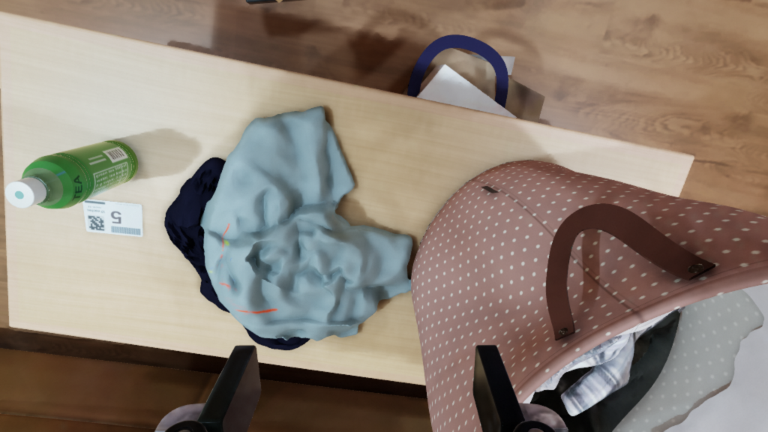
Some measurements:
1. At what distance from the camera does the light blue shirt at pixel (280, 238) appear, in cm?
62.6 cm
2. the depth at the card at pixel (131, 221), in cm?
70.8 cm
3. For this image, determine the depth of the green bottle at pixel (80, 175). I need it in cm.
53.9 cm
